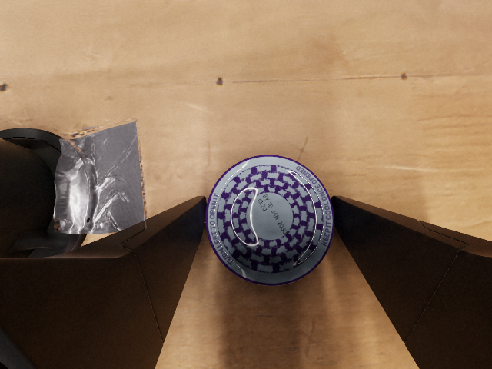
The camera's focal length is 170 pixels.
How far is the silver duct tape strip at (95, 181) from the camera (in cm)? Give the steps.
Real span ≈ 6.6 cm
Edge pixels: (91, 133), (100, 233)
Apparent span = √((100 - 91)² + (233 - 133)²) = 100 px
Distance = focal length · real span / apparent span = 170 · 6.6 / 100 = 11.2 cm
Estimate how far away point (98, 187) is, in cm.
10.7
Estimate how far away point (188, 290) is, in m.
0.097
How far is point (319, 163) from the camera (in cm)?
11.2
